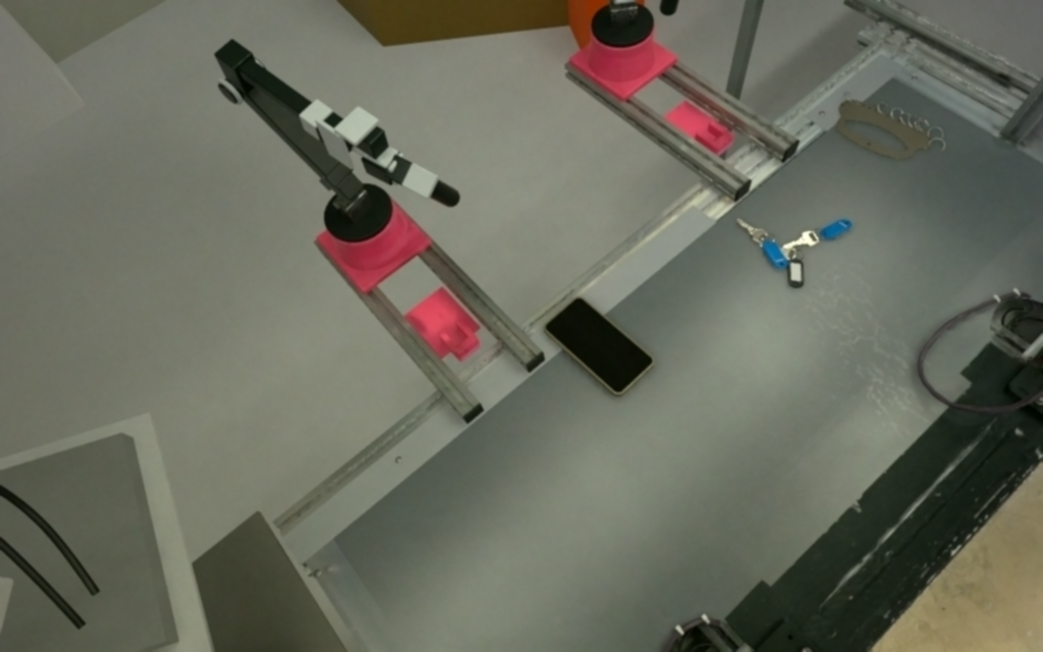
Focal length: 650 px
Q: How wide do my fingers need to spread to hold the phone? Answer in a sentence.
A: I'd say 77 mm.
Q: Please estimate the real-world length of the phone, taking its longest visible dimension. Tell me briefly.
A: 151 mm end to end.
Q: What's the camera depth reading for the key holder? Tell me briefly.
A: 1027 mm or so.
